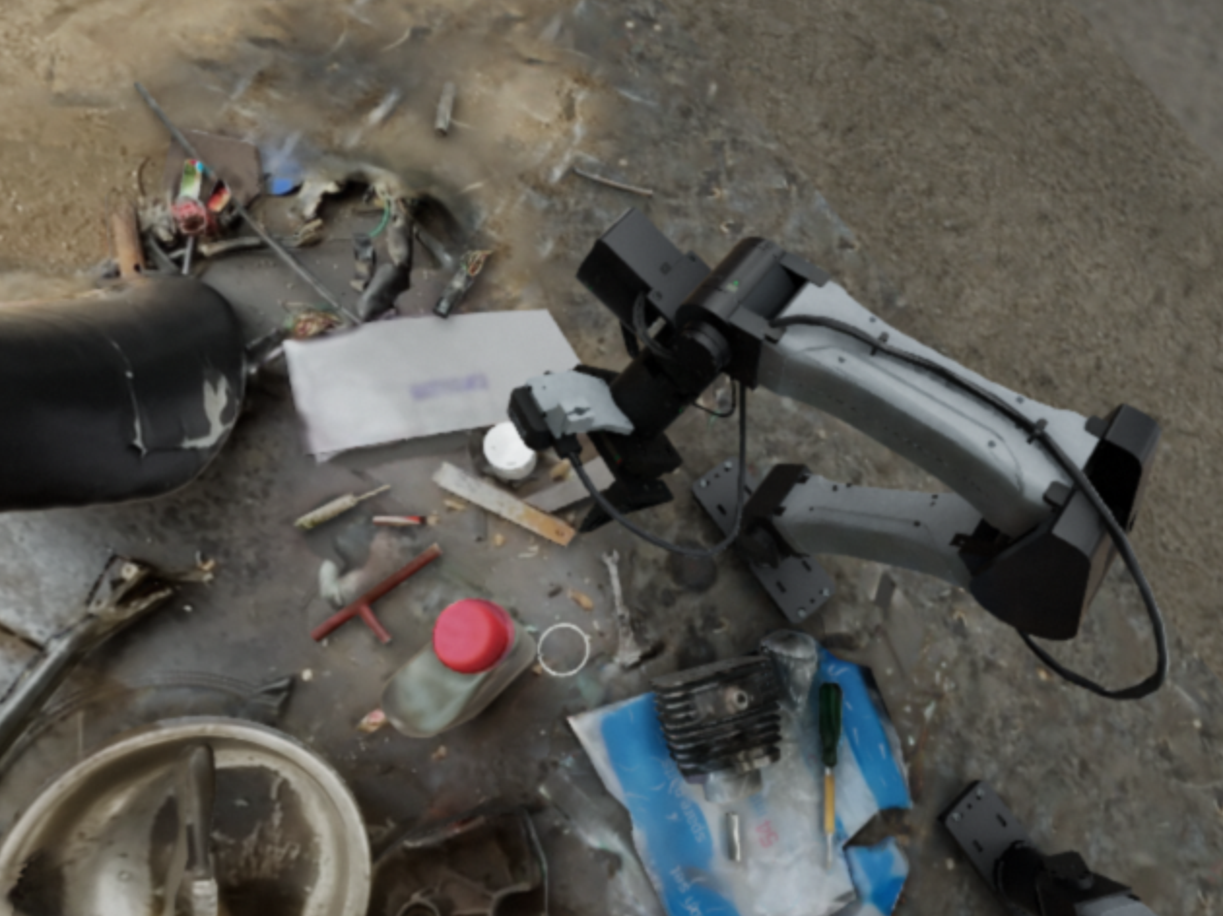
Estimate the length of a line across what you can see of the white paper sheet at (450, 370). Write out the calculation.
Actual span ≈ 31.6 cm
Edges: (293, 396), (574, 351)
Span in pixels = √((574 − 293)² + (396 − 351)²) = 285 px
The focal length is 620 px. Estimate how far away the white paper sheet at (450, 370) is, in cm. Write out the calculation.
Depth = focal length × actual span ÷ span in pixels = 620 × 31.6 ÷ 285 = 68.7 cm
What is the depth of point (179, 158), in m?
0.72
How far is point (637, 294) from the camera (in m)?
0.43
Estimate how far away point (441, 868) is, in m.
0.58
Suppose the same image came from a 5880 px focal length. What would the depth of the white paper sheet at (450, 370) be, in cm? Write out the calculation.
Depth = focal length × actual span ÷ span in pixels = 5880 × 31.6 ÷ 285 = 652.0 cm
